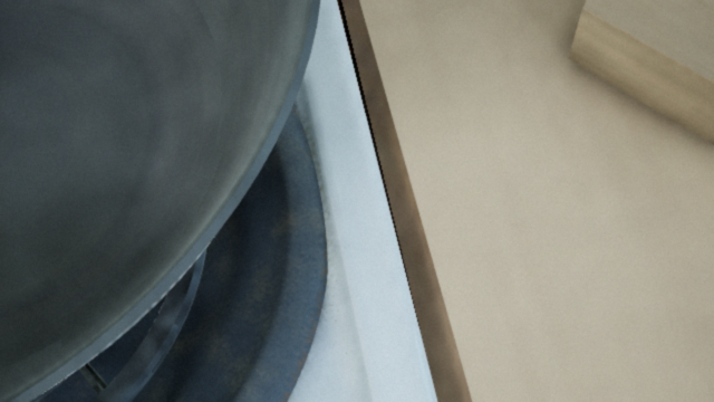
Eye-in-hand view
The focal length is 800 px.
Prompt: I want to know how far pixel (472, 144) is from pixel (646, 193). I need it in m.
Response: 0.064

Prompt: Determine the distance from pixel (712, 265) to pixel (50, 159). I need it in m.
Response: 0.231

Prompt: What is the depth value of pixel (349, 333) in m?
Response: 0.262

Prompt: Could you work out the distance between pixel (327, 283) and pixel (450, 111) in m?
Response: 0.083

